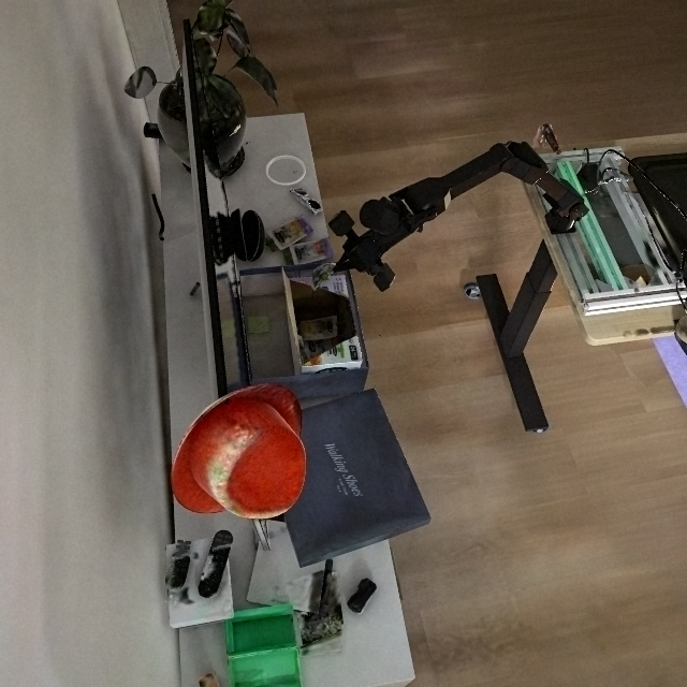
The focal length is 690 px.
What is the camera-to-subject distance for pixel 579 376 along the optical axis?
238.1 cm

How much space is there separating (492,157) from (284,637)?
1046 millimetres

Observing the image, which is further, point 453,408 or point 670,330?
point 453,408

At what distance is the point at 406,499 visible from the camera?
1379mm

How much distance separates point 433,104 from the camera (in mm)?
3069

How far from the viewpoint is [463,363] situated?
2394 millimetres

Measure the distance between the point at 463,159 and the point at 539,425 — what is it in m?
1.272

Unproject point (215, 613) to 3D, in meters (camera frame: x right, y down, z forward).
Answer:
(-0.236, 0.497, 1.266)

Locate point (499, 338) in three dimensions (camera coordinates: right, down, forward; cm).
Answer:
(53.0, -1.6, 233.6)

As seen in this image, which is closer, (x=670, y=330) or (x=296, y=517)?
(x=296, y=517)

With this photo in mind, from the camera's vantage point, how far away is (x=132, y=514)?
1156 mm

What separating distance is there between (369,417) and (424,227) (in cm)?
140.1

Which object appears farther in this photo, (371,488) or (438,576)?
(438,576)

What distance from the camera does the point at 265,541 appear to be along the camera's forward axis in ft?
4.436

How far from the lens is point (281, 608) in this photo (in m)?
1.346

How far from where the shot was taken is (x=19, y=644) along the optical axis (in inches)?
23.98

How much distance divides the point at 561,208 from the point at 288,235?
2.359 feet
